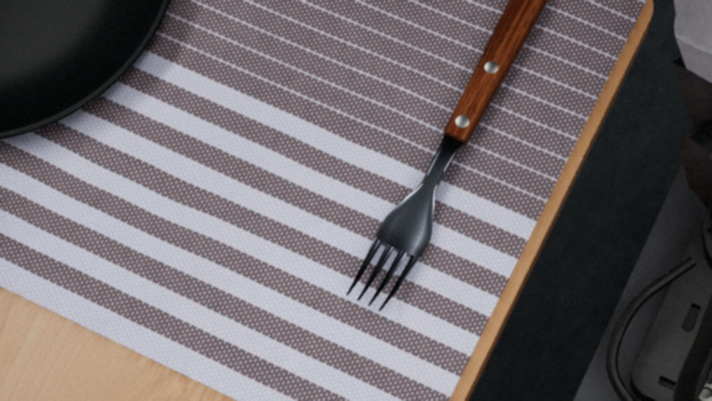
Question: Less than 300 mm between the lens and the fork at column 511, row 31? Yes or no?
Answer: no

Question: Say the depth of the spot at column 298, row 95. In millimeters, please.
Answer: 809 mm

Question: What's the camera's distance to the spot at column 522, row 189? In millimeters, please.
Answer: 782 mm

